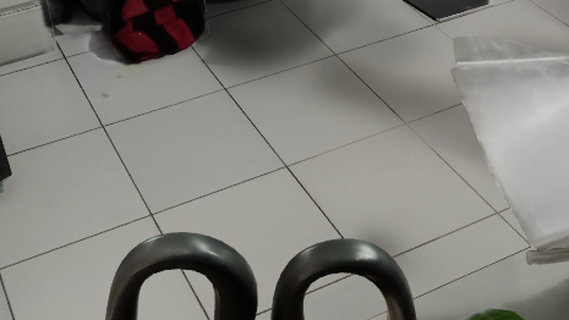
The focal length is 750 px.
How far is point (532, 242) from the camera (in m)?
0.307
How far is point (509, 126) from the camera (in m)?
0.341
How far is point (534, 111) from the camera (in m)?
0.346
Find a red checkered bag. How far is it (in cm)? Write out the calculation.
Position in the image: (157, 31)
Edges: (108, 31), (205, 7)
Apparent span = √((205 - 108)² + (31 - 7)²) = 100 px
Real span ≈ 24.9 cm
Distance from the camera = focal length × real span / apparent span = 750 × 24.9 / 100 = 186.8 cm
